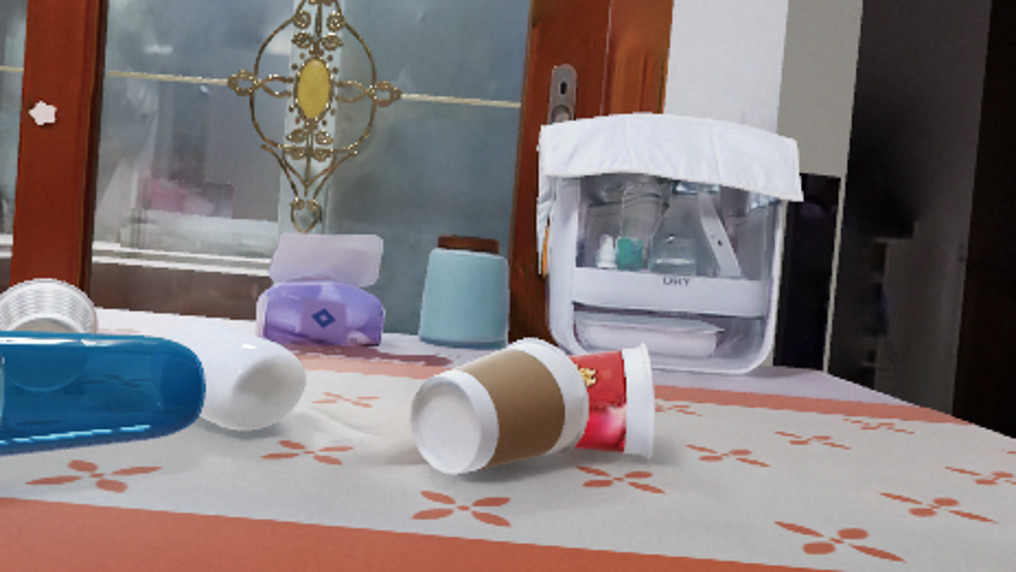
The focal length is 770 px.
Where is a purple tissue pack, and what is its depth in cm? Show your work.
Location: (305, 261)
Edges: (318, 345), (322, 234)
Size in the image = √((322 - 318)² + (345 - 234)²) = 111 px
Real size ≈ 12.8 cm
Distance from the camera = focal length × real size / size in the image = 770 × 12.8 / 111 = 88.8 cm
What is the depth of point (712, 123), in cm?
94.2
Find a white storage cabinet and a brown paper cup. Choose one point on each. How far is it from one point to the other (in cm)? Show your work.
White storage cabinet: pixel (618, 189), depth ≈ 105.0 cm
Brown paper cup: pixel (513, 410), depth ≈ 41.6 cm
Gap across the image ≈ 24.8 cm
Depth gap = 105.0 - 41.6 = 63.4 cm
Straight-line distance = √(gap across the image² + depth gap²) = √(24.8² + 63.4²) = 68.1 cm
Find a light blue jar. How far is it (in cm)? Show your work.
Location: (458, 312)
Edges: (462, 347), (473, 236)
Size in the image = √((473 - 462)² + (347 - 236)²) = 112 px
Real size ≈ 14.0 cm
Distance from the camera = focal length × real size / size in the image = 770 × 14.0 / 112 = 96.2 cm
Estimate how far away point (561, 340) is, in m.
0.916
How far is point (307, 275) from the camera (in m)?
0.888
